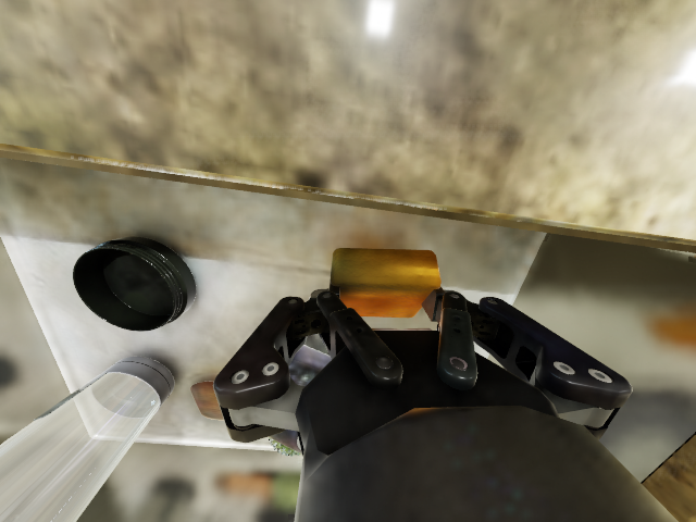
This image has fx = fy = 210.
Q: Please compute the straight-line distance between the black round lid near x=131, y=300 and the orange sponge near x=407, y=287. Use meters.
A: 0.294
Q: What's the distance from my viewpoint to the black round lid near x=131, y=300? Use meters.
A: 0.231
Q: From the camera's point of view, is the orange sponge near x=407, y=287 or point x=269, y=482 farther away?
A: point x=269, y=482
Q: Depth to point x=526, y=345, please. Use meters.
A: 0.094
